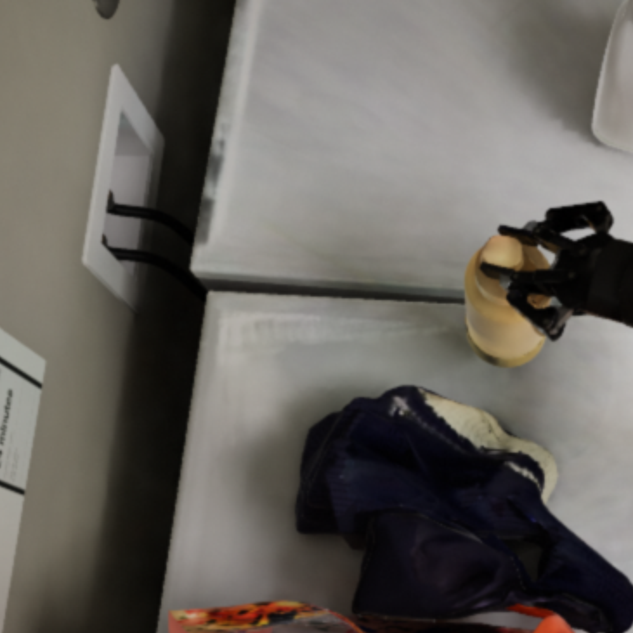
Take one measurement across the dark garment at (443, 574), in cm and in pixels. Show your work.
Physical span ≈ 10.2 cm
Edge pixels: (441, 620), (447, 520)
Span in pixels = sqrt((447 - 441)^2 + (620 - 520)^2) = 100 px
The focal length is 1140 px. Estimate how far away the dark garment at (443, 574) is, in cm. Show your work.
Distance from the camera = focal length * physical span / span in pixels = 1140 * 10.2 / 100 = 116.3 cm
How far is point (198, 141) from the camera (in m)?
1.938
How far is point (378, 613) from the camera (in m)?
1.152
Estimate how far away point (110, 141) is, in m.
1.500
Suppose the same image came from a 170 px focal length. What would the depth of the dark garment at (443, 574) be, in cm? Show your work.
Distance from the camera = focal length * physical span / span in pixels = 170 * 10.2 / 100 = 17.3 cm
